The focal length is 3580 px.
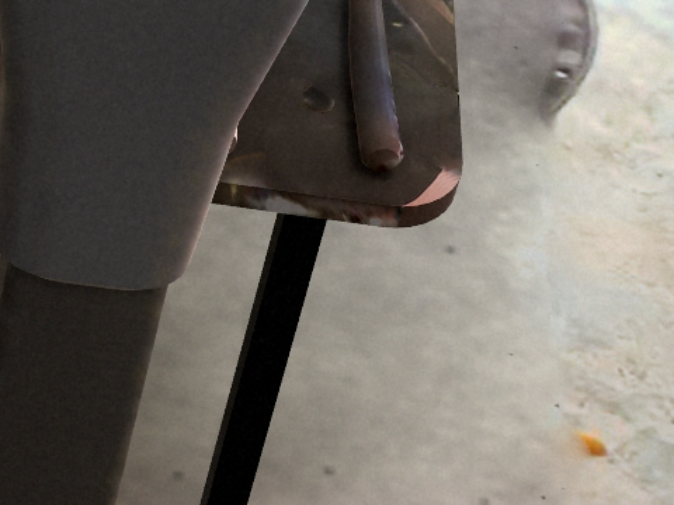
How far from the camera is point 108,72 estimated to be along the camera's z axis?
2469mm

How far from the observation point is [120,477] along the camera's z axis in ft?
9.15

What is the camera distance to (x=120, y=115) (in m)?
2.50

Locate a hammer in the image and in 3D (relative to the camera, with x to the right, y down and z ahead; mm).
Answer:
(368, 70), at (26, -151, 2982)

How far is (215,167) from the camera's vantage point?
2559 millimetres

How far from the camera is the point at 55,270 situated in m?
2.61

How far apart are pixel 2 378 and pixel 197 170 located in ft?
0.88

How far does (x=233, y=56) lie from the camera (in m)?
2.46

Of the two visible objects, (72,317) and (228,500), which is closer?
(72,317)

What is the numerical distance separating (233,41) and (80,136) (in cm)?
14.2

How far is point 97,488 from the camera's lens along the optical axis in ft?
9.15

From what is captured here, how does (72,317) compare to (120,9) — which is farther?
(72,317)

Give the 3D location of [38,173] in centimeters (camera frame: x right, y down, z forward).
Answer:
(-21.2, -5.6, 254.2)

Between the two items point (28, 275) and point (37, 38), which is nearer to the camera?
point (37, 38)

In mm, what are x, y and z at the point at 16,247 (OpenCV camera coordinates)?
(-233, -4, 2602)

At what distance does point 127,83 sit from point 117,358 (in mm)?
289

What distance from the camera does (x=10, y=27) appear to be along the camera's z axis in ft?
8.07

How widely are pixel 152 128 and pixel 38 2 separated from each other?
0.456ft
